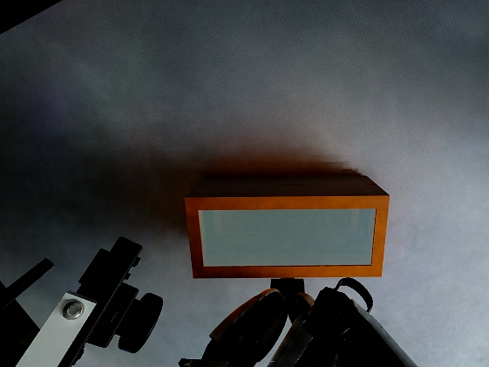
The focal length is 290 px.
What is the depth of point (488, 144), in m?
0.23
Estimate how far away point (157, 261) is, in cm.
25.8
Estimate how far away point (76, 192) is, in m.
0.24
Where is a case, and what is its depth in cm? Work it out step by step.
Pixel: (335, 230)
Edges: (189, 241), (385, 239)
Span in pixels = sqrt((385 - 189)^2 + (241 - 239)^2) = 196 px
Physical span ≈ 13.1 cm
Distance = focal length * physical span / span in pixels = 290 * 13.1 / 196 = 19.4 cm
